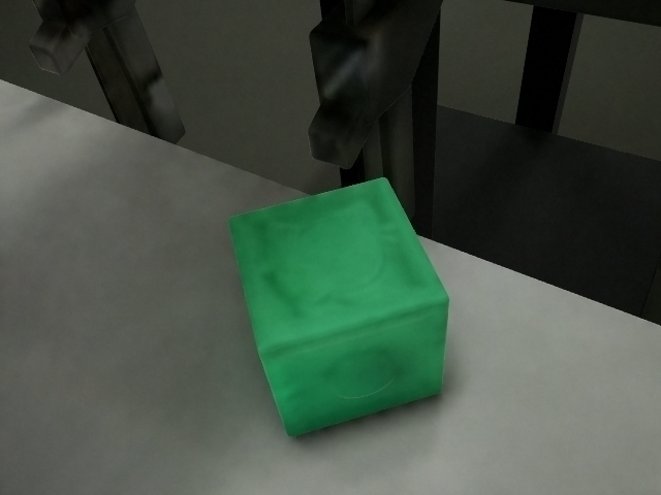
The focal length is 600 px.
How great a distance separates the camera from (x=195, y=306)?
0.24 m

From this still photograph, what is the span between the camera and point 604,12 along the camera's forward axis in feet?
0.67

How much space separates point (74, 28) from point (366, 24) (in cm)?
18.0

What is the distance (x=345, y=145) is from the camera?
251mm

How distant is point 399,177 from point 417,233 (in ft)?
1.01

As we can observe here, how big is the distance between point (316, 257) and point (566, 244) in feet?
2.77

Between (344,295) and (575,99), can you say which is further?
(575,99)

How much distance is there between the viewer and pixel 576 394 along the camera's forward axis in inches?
7.77

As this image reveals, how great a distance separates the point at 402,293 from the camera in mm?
166

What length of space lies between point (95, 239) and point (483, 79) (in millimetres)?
1479

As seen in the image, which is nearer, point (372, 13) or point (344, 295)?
point (344, 295)

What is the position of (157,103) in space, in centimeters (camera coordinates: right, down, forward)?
(-11.5, -9.6, 39.9)

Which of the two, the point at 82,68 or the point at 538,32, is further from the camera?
the point at 82,68

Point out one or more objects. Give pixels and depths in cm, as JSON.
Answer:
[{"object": "green cube", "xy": [306, 291], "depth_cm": 16.9}]

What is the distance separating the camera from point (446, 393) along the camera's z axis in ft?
0.66

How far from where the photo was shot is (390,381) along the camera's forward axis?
18.7 centimetres

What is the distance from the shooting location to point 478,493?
18.0cm

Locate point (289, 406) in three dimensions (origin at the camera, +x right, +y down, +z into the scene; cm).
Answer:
(-1.2, 4.8, 18.1)
